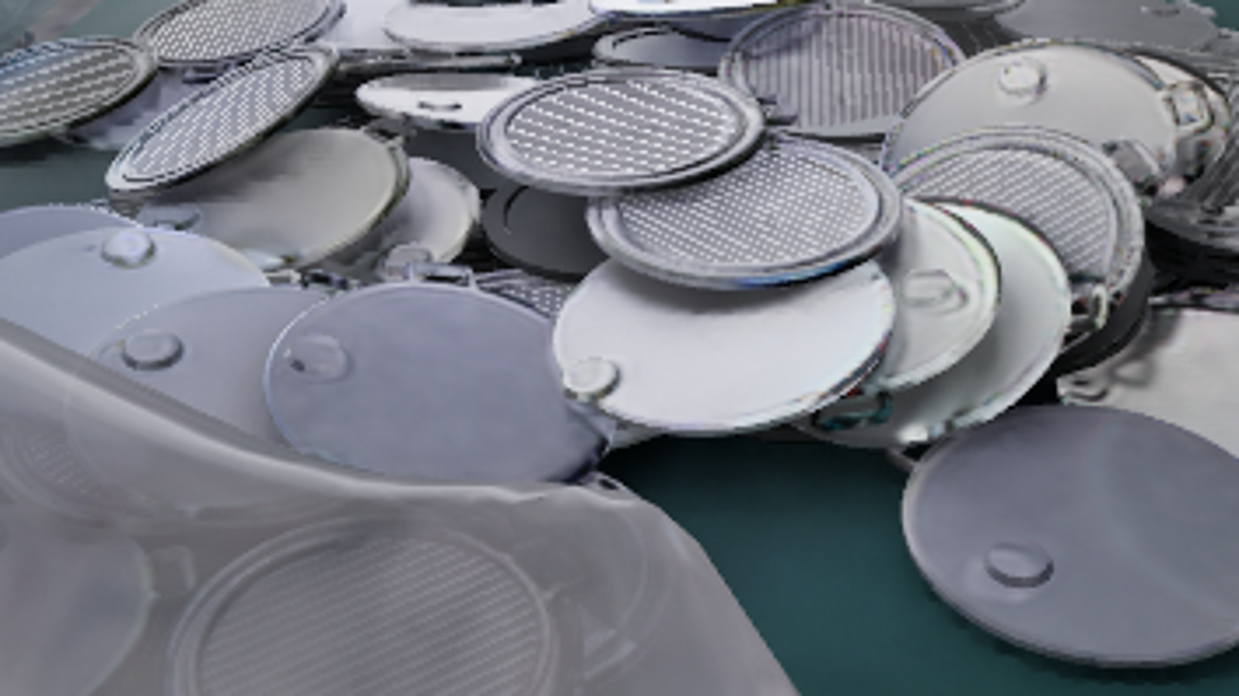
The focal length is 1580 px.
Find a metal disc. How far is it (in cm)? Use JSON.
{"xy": [652, 120], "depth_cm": 23.0}
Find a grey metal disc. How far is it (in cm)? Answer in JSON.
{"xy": [1076, 498], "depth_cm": 17.9}
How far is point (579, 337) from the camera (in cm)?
19.6
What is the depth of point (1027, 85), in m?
0.229
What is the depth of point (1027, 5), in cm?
32.3
